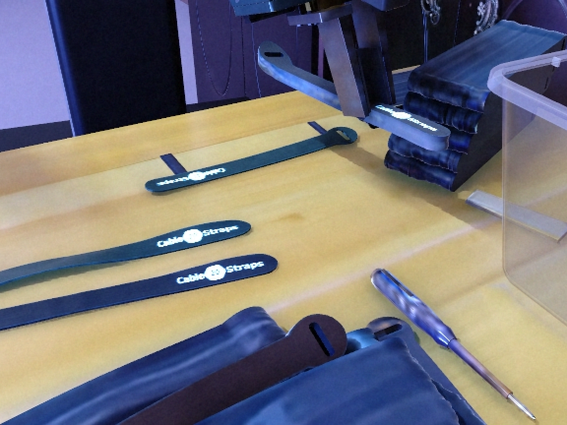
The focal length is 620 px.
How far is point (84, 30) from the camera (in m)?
0.71
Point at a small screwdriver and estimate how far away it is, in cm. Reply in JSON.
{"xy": [426, 316], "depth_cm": 37.4}
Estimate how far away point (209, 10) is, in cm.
149.5
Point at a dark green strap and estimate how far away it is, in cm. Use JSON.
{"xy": [190, 240], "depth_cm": 43.9}
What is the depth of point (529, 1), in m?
0.82
